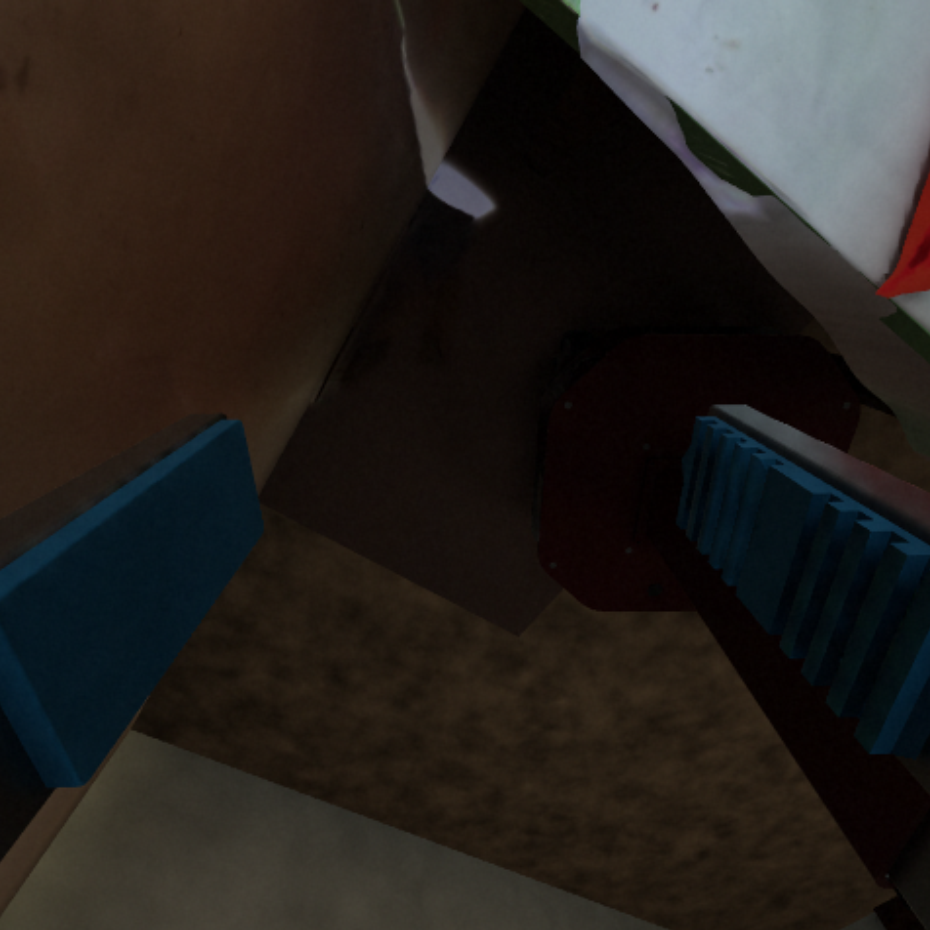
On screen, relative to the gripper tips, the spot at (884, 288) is higher.
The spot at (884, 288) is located 27.3 cm from the end effector's fingertips.
